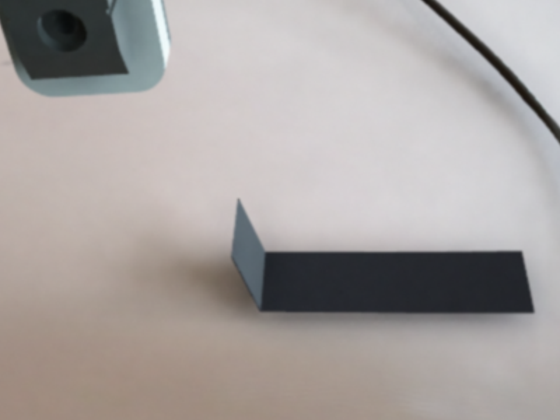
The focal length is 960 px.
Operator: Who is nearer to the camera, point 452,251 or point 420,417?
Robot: point 420,417
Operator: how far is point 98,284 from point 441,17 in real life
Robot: 132 mm
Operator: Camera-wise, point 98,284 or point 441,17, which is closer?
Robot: point 98,284
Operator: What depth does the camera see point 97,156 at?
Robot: 255 mm
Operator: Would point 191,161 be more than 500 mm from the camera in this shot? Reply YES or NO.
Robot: NO
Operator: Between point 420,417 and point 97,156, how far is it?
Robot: 115 mm
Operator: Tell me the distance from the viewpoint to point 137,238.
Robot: 230 mm
